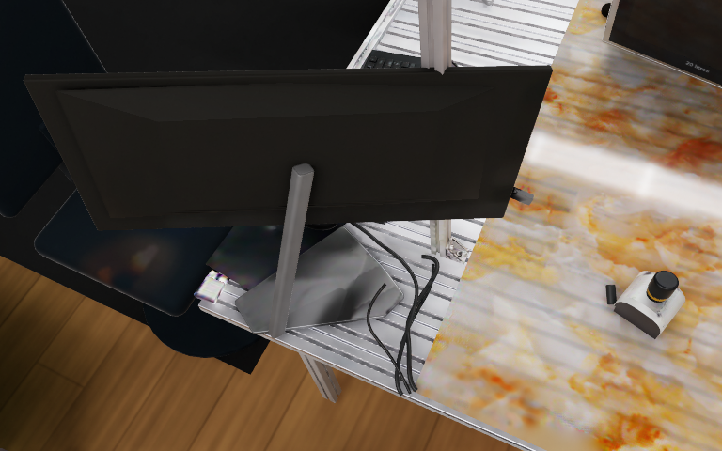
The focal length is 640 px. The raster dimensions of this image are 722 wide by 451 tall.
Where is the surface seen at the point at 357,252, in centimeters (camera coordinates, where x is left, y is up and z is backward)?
(0.6, -4.8, -114.9)

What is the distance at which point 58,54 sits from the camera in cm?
149.1

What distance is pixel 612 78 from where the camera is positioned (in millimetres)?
1304

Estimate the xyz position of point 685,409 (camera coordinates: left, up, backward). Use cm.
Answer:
(-48.3, -27.3, -95.4)

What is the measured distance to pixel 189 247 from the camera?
1520 millimetres

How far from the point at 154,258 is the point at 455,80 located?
993 millimetres

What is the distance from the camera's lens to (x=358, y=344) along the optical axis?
1.068 meters

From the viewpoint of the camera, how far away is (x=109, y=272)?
4.953 ft

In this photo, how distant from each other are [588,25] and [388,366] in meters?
0.870

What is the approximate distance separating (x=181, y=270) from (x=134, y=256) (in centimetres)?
13.0

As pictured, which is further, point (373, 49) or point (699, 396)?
point (373, 49)

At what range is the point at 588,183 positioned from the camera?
3.870 ft

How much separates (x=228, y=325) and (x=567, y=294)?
1.117m

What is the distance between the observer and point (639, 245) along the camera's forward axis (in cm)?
110.2

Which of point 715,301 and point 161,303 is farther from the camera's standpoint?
point 161,303

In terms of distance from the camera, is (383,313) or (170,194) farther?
(383,313)

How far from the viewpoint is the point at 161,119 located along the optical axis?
745 mm
